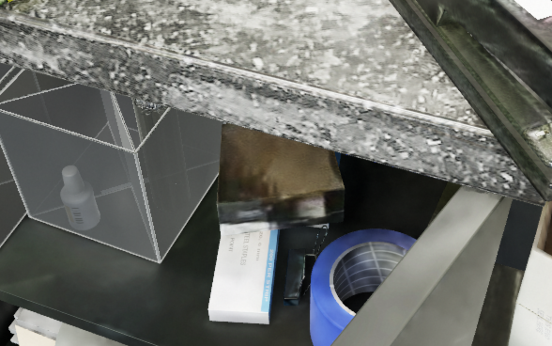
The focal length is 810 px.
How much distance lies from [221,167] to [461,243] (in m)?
0.432

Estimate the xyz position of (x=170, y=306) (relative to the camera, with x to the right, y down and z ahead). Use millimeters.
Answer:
(-96, 121, 737)

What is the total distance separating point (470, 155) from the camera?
0.357 m

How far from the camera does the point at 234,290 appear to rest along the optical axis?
2.377ft

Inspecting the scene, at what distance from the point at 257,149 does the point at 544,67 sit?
496 millimetres

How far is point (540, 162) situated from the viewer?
317mm

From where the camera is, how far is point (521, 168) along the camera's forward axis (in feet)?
1.067

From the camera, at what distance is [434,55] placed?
0.375 meters

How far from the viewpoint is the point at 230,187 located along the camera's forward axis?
2.443 feet

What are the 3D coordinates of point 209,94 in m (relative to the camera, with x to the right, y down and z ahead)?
(-0.032, -0.038, 0.394)

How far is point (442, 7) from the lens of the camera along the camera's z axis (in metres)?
0.362

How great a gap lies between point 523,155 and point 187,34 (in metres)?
0.171

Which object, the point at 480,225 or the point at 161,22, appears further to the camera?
the point at 161,22

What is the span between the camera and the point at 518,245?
1302mm

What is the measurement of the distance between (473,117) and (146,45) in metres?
0.158

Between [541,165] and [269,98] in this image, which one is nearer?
[541,165]

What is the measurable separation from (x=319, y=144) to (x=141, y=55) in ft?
0.317

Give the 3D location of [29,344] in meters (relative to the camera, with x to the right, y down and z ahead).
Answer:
(-0.331, 0.230, 1.091)

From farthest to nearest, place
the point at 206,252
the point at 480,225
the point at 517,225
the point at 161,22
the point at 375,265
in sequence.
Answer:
the point at 517,225 → the point at 206,252 → the point at 375,265 → the point at 161,22 → the point at 480,225

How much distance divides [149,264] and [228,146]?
0.136 m

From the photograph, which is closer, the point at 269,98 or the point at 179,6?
the point at 269,98

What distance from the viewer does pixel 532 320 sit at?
2.123 ft

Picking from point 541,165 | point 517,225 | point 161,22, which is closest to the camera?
point 541,165
